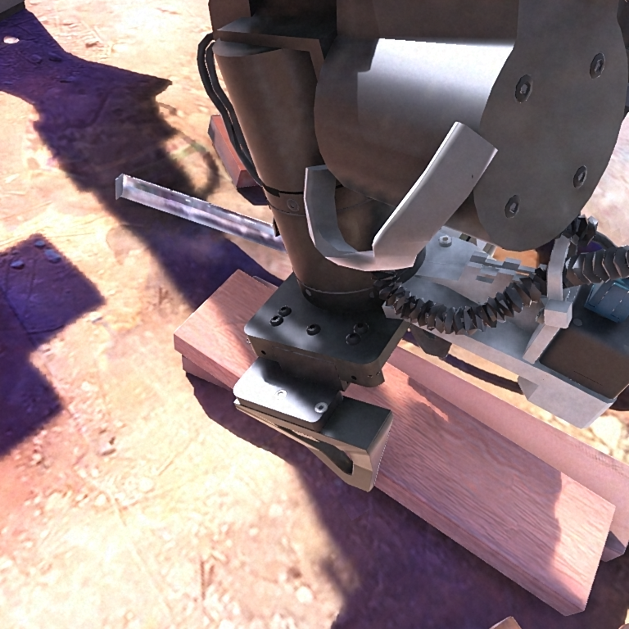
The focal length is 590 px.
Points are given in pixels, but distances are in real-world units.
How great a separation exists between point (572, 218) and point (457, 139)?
5.3cm

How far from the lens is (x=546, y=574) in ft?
0.951

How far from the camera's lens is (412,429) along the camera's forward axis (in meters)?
0.323

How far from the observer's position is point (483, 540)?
11.59 inches

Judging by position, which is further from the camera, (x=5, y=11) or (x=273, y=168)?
(x=5, y=11)

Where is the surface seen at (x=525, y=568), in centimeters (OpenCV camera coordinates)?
(10.4, 12.5, 29.0)

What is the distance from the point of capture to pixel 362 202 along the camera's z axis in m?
0.206

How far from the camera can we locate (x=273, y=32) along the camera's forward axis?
0.175 m

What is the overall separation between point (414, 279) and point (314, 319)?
4.3 cm

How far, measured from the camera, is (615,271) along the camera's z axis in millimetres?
174

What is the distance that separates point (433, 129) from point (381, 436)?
12.8 cm

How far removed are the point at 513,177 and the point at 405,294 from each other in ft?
0.262

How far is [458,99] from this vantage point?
0.409ft

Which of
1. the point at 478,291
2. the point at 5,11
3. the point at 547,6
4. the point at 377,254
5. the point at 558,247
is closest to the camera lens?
the point at 547,6

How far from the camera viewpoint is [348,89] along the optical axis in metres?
0.151

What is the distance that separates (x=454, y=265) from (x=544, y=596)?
0.602ft

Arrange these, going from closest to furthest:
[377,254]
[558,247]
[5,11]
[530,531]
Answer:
[377,254] → [558,247] → [530,531] → [5,11]

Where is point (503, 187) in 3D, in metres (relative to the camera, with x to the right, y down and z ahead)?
(0.043, -0.029, 0.133)

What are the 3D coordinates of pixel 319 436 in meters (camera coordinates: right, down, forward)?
(0.002, 0.049, 0.233)

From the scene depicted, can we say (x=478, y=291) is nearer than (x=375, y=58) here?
No

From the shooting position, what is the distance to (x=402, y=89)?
137 millimetres

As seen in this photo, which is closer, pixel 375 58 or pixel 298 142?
pixel 375 58

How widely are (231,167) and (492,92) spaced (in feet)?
1.142
